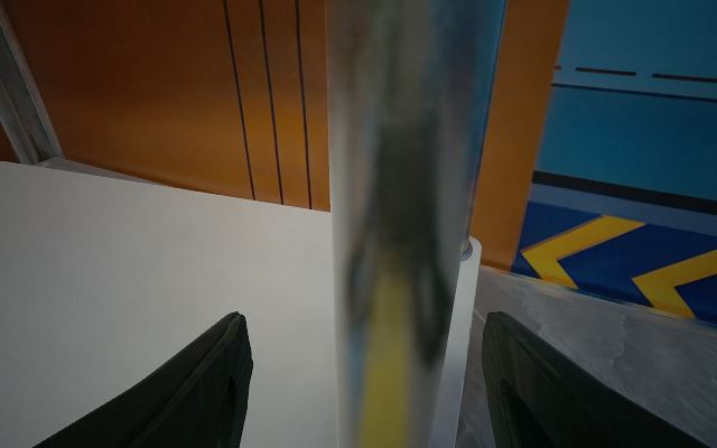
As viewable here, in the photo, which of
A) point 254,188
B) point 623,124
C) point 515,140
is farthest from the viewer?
point 254,188

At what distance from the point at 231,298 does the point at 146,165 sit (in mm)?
380

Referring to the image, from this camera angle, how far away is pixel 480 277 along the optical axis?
352mm

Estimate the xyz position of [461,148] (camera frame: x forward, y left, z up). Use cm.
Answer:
(6.2, -1.5, 1.1)

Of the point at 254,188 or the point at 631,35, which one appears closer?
the point at 631,35

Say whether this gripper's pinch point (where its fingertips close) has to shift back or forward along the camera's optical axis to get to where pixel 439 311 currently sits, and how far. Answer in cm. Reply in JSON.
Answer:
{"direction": "back", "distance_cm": 2.3}

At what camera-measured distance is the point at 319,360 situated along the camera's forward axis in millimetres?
194

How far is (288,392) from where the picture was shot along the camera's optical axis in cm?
18.0

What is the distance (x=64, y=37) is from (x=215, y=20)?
22.2cm

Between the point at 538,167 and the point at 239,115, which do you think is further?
the point at 239,115

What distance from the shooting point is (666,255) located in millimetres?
321

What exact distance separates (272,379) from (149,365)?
0.183ft

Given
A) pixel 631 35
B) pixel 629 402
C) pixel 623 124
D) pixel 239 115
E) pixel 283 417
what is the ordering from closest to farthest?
pixel 629 402
pixel 283 417
pixel 631 35
pixel 623 124
pixel 239 115

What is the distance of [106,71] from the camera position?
0.48m

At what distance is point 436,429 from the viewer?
0.17 meters

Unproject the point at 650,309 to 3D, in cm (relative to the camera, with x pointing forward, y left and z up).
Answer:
(33.7, -22.6, -6.6)

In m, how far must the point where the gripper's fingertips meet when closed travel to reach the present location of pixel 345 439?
0.03

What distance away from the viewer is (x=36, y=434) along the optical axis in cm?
16.4

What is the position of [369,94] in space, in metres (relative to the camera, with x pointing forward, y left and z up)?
(0.057, -0.001, 0.017)

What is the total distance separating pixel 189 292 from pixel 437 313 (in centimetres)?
18.7

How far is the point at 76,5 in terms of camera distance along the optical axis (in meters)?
0.46

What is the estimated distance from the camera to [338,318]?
0.09 m

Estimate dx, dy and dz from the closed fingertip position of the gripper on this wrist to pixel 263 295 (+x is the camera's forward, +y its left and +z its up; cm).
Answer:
(12.9, 5.2, -1.2)

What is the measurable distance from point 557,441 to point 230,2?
40.9 cm

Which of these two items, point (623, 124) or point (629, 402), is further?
point (623, 124)

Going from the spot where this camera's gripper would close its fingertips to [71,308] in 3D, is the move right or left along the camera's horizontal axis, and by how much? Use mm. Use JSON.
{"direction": "left", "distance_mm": 148}

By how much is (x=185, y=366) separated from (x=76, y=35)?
0.54 metres
